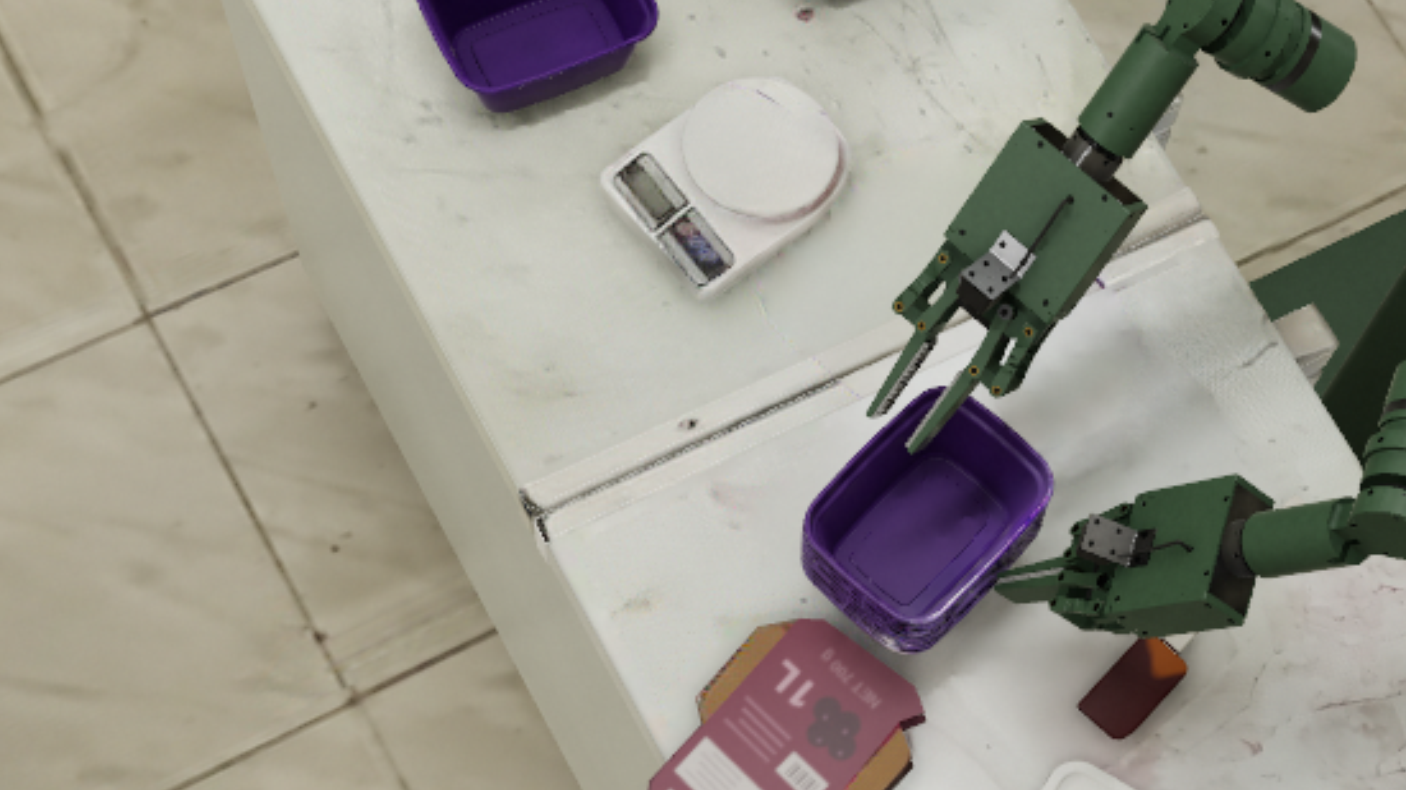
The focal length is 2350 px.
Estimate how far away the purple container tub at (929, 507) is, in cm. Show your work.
Real size ≈ 12.8 cm
Edge pixels: (868, 442), (992, 567)
Size in the image = √((992 − 868)² + (567 − 442)²) = 176 px
Depth = focal length × real size / size in the image = 2350 × 12.8 / 176 = 170.9 cm
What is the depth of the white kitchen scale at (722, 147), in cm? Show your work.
Real size ≈ 18.0 cm
Edge pixels: (644, 244), (825, 111)
Size in the image = √((825 − 644)² + (244 − 111)²) = 225 px
Depth = focal length × real size / size in the image = 2350 × 18.0 / 225 = 188.0 cm
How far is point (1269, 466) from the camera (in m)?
1.857
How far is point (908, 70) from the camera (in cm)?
191.5
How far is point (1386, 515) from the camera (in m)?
1.403
